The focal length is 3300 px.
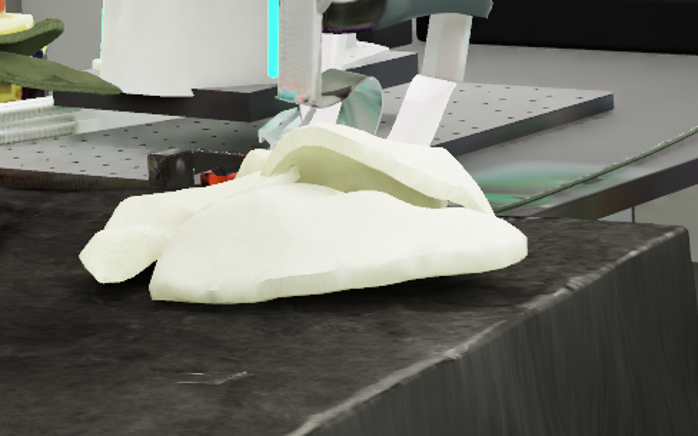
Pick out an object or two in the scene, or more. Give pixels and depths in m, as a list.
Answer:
- pale green cloth [365, 190]: 1.810 m
- red plush turnip [2, 63]: 1.623 m

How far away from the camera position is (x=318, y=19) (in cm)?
208.5

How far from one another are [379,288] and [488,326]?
0.357 ft

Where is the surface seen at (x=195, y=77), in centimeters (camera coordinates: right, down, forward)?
(-10.4, -9.5, 224.2)

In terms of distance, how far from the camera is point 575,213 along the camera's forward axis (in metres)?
2.115

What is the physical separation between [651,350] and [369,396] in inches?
14.08

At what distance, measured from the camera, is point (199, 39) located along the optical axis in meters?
2.244

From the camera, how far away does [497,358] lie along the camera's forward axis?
64.58 inches

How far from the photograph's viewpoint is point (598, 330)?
175.6 cm

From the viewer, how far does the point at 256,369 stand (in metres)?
1.578

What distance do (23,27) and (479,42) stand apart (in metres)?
0.534

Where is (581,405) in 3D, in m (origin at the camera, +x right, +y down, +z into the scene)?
(0.122, 0.099, 1.741)

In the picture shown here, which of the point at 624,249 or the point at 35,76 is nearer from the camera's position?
the point at 35,76

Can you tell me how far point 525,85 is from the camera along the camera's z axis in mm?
2622

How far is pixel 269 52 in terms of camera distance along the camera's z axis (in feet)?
7.383

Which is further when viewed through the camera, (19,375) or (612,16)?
(612,16)

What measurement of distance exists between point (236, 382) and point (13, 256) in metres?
0.347
